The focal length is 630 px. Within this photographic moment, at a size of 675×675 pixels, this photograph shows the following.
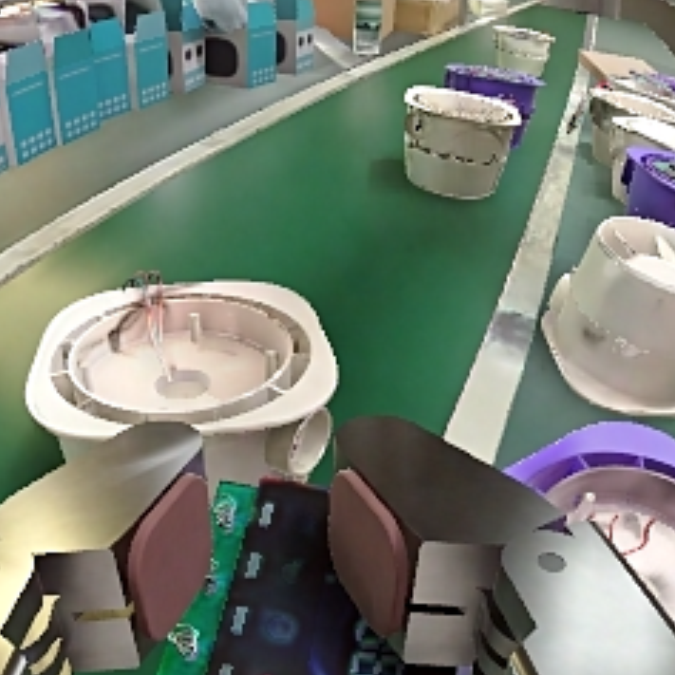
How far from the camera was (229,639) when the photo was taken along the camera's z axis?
0.126 m

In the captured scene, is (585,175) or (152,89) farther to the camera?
(152,89)

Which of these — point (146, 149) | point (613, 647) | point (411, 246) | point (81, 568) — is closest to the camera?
point (613, 647)

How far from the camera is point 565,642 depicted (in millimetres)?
79

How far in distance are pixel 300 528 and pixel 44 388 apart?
0.157 meters

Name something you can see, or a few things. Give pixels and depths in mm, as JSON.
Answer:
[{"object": "white housing", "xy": [610, 106], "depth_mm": 834}]

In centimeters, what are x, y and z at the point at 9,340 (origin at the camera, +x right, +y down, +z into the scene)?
(-25.8, 0.0, 45.1)

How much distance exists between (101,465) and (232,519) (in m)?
0.042

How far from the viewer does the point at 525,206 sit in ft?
2.417

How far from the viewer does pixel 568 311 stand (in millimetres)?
461

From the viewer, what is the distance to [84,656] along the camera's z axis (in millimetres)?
105

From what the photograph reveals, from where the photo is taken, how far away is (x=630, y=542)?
0.791 feet

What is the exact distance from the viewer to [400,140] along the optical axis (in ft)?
2.927

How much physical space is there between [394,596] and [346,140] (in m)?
0.830

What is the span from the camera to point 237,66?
1.042m

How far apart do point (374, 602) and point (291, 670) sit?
25 mm

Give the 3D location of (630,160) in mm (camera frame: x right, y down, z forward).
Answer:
(327, -195, 629)

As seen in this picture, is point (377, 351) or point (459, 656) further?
point (377, 351)
